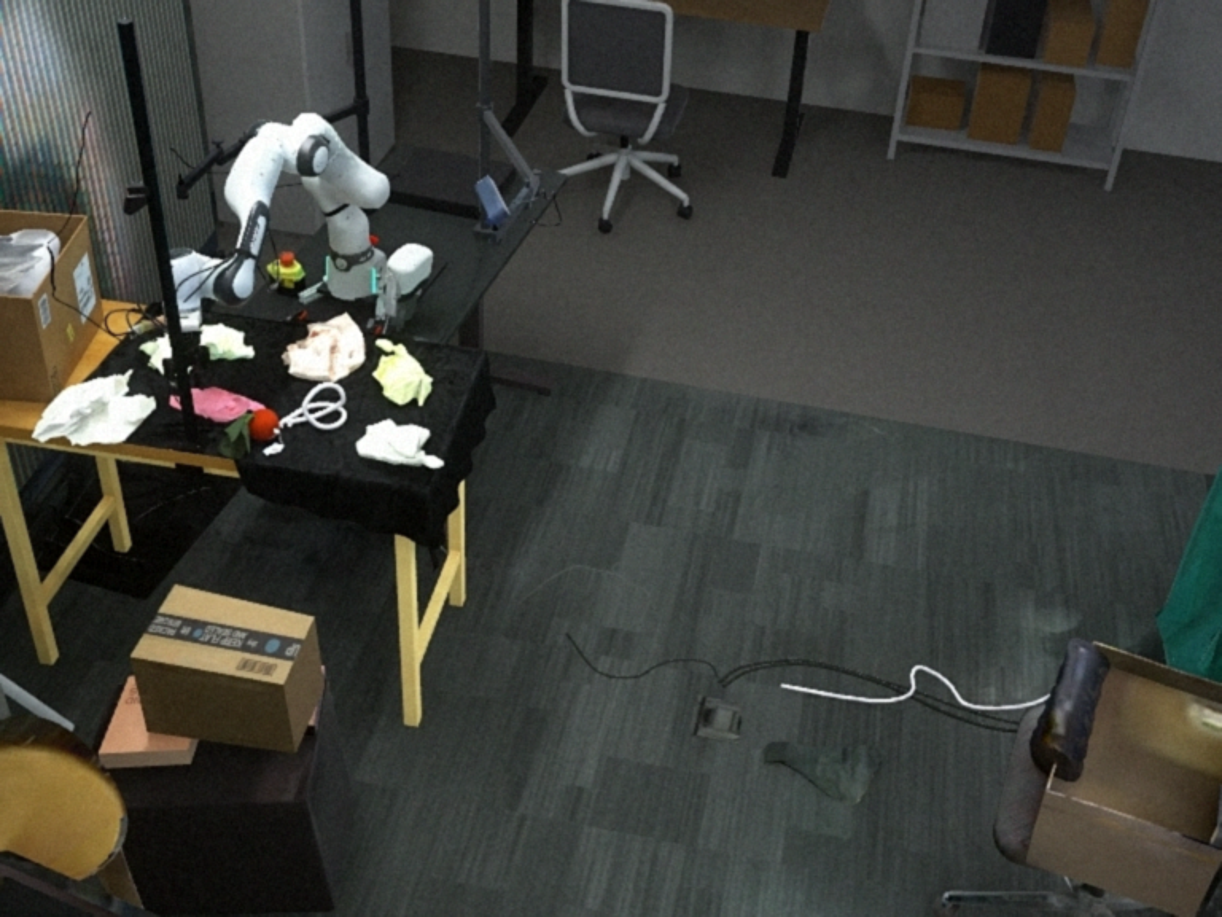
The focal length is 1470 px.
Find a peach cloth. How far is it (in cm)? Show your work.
Pixel: (326, 357)
Edge pixels: (288, 364), (362, 339)
Span in pixels = sqrt((362 - 288)^2 + (364 - 339)^2) = 78 px
True span ≈ 20.5 cm
Depth = focal length * true span / span in pixels = 1470 * 20.5 / 78 = 386.3 cm
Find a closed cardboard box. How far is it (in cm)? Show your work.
Pixel: (186, 661)
Edge pixels: (132, 651), (321, 695)
Span in pixels = sqrt((321 - 132)^2 + (695 - 651)^2) = 194 px
True span ≈ 43.3 cm
Depth = focal length * true span / span in pixels = 1470 * 43.3 / 194 = 328.1 cm
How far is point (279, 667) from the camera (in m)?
3.109
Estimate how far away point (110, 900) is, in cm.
242.6
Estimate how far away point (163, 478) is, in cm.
483.7
